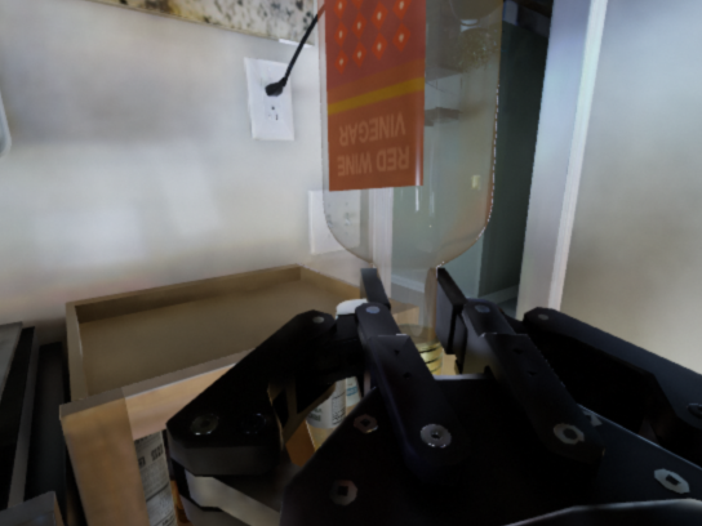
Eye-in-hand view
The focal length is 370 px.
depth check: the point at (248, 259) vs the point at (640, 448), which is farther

the point at (248, 259)

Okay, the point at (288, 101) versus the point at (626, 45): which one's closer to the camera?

the point at (288, 101)

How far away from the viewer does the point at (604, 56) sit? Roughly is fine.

128 cm

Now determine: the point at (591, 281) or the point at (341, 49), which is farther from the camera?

the point at (591, 281)

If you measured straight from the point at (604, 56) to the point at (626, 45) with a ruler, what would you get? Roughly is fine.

6 cm

